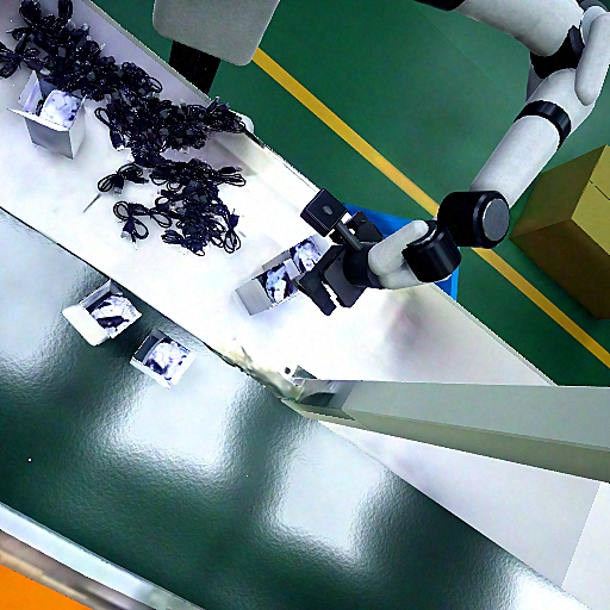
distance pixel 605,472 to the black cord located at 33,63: 974 mm.
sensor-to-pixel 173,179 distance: 922 mm.
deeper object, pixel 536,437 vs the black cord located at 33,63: The black cord located at 33,63.
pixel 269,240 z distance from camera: 984 mm.
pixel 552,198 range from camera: 2085 mm.
